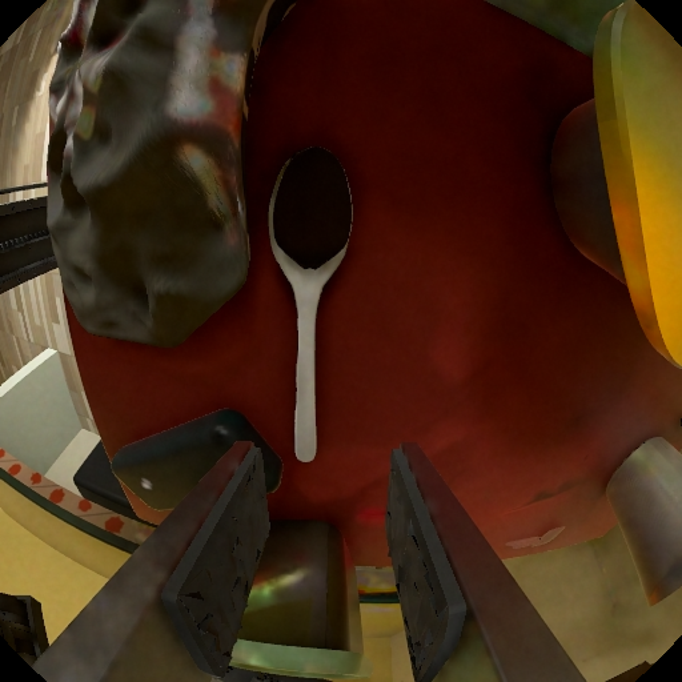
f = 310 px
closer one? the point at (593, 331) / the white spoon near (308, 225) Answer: the white spoon near (308, 225)
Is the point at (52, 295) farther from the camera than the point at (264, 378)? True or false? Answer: true
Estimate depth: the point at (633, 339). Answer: 13.1cm
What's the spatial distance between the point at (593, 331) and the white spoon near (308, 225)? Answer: 15.5cm
